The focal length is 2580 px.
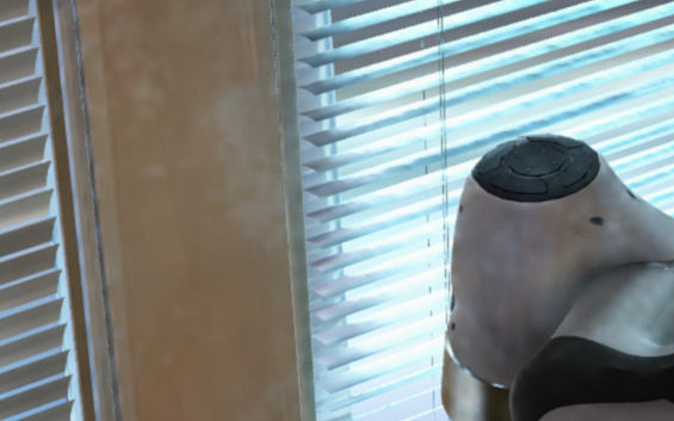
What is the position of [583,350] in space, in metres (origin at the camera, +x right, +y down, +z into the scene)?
(0.128, 0.072, 1.335)

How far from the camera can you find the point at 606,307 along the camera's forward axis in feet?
4.484

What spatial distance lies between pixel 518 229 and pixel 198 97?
1.129ft

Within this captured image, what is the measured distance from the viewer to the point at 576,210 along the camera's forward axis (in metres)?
1.388

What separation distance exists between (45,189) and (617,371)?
48.2 cm

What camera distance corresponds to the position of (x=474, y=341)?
1.459 meters

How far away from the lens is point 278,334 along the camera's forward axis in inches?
69.74

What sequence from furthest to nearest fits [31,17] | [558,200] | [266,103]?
[266,103]
[31,17]
[558,200]

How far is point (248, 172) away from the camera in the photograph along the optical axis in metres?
1.711

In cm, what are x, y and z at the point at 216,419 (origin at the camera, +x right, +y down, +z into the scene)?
(-8.2, 14.3, 176.4)

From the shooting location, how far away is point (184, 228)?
1696 millimetres

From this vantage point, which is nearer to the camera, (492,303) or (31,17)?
(492,303)

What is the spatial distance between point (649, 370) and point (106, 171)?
46.9 centimetres

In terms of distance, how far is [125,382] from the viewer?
67.31 inches

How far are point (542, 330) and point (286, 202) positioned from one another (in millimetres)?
355

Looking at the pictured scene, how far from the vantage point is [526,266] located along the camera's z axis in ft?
4.603

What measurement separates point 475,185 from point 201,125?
0.316 m

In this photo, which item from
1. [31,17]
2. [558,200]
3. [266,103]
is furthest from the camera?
[266,103]

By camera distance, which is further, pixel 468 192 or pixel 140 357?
pixel 140 357

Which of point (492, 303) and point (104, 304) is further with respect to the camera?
point (104, 304)

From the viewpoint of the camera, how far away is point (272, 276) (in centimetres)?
175.2

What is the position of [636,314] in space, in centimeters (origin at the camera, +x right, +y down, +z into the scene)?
(15.8, 5.5, 135.6)

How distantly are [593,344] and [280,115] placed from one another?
0.437 metres
